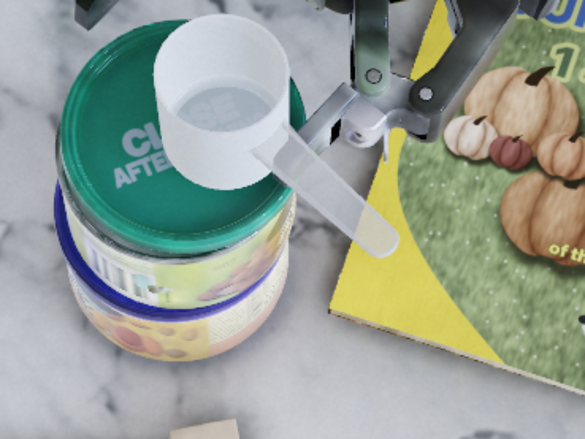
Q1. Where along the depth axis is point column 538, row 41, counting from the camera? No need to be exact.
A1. About 5 feet.

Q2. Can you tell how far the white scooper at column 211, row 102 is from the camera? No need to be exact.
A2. About 5 feet.

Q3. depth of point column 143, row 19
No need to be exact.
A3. About 5 feet.

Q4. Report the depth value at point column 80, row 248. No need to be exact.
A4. About 5 feet.

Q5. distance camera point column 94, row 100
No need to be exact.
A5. About 5 feet.

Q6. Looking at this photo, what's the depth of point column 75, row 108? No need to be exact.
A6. About 5 feet.

